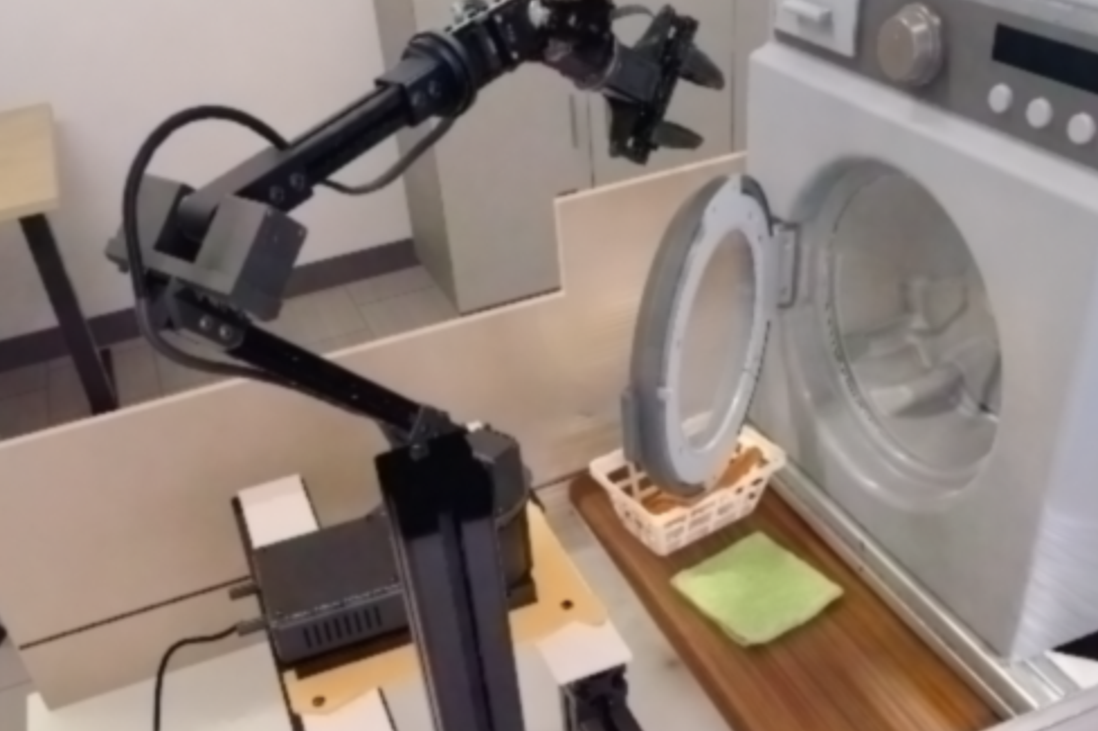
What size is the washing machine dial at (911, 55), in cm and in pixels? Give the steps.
True size ≈ 4.9 cm
Endpoints: (911, 5), (911, 85)
Size in the image = 85 − 5 = 80 px
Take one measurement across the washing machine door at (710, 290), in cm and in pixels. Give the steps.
True size ≈ 23.5 cm
Endpoints: (662, 492), (739, 173)
Size in the image = √((739 − 662)² + (492 − 173)²) = 328 px
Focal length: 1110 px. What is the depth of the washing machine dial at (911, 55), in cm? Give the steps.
Distance from the camera = focal length × true size / size in the image = 1110 × 4.9 / 80 = 68.0 cm
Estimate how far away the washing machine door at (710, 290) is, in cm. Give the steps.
Distance from the camera = focal length × true size / size in the image = 1110 × 23.5 / 328 = 79.5 cm
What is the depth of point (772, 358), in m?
0.98
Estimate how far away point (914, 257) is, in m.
0.94
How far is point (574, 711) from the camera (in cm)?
78.5
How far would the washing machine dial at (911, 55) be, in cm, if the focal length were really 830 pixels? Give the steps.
Distance from the camera = focal length × true size / size in the image = 830 × 4.9 / 80 = 50.8 cm
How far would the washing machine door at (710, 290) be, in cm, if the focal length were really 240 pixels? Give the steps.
Distance from the camera = focal length × true size / size in the image = 240 × 23.5 / 328 = 17.2 cm
